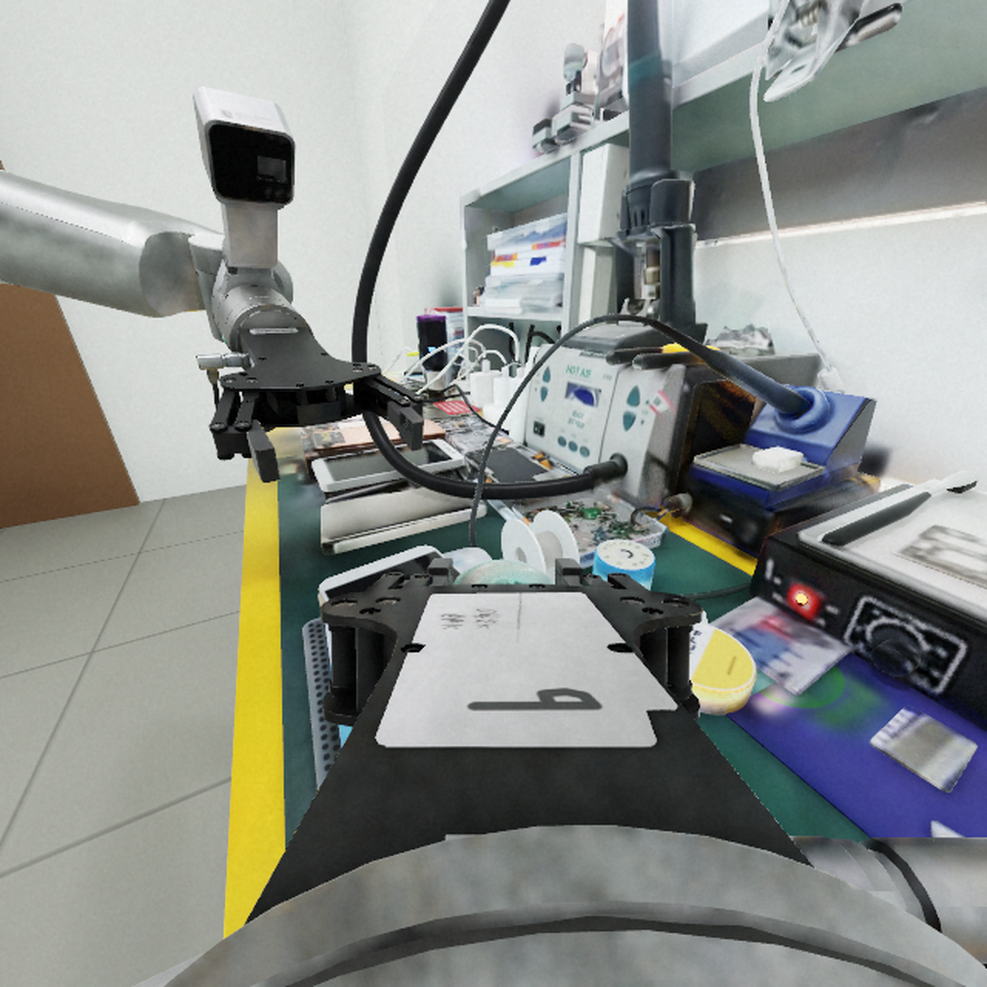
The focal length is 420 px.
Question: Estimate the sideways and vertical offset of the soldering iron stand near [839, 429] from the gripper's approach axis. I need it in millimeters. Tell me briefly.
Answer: Move 267 mm to the right and 78 mm up.

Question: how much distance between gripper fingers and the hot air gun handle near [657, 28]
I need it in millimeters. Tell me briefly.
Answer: 443 mm in a straight line.

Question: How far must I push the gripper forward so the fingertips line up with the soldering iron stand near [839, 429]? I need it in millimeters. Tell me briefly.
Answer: 163 mm.

